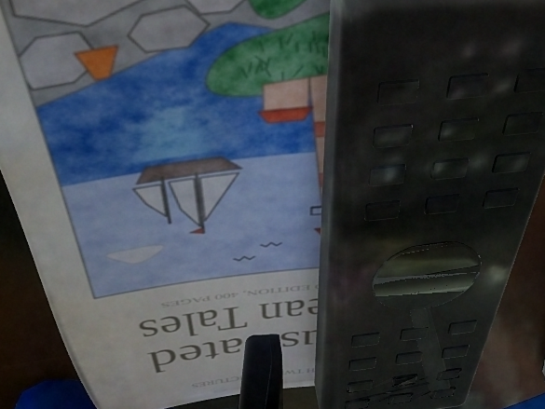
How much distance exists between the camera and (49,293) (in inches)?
8.64

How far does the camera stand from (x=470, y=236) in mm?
193

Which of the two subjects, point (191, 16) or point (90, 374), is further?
point (90, 374)

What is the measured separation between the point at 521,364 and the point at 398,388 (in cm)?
11.8

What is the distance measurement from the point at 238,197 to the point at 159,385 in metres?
0.092

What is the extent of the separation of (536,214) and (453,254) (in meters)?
0.078

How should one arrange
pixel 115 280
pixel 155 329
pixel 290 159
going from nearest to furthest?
pixel 290 159 → pixel 115 280 → pixel 155 329

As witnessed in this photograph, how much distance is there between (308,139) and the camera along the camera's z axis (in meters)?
0.194

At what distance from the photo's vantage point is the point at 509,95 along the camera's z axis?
15.9 cm

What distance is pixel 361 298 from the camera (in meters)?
0.207

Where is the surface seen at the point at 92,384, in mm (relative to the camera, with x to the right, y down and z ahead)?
(-59, 59, 256)

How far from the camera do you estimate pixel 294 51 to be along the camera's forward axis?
17.4 cm

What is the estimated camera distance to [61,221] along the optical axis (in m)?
0.199

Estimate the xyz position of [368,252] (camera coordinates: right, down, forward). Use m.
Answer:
(0.024, 0.012, 0.192)

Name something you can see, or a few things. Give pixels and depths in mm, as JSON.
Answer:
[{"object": "black remote", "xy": [406, 318], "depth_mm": 217}]

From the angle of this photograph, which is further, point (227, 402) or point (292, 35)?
point (227, 402)

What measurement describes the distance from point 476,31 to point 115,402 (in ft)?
0.600

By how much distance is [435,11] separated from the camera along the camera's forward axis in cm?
14.1
